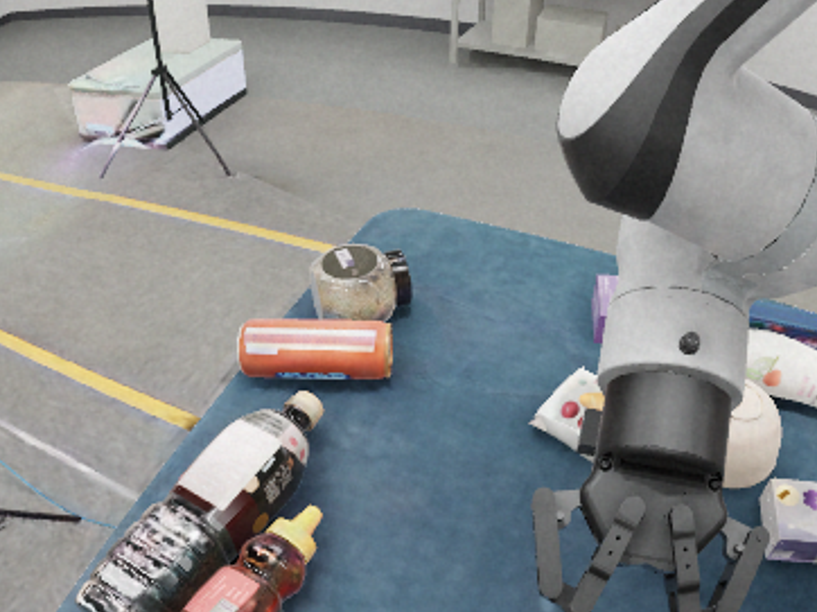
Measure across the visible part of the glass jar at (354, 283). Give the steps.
Real size ≈ 8.4 cm
Edges: (311, 283), (394, 283)
Size in the image = 394 - 311 = 83 px
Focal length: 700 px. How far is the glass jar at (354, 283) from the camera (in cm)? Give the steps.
Depth = focal length × real size / size in the image = 700 × 8.4 / 83 = 70.8 cm
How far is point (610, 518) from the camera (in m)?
0.364
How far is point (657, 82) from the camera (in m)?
0.274
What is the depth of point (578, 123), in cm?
30.8
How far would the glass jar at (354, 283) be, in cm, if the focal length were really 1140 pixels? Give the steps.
Depth = focal length × real size / size in the image = 1140 × 8.4 / 83 = 115.4 cm
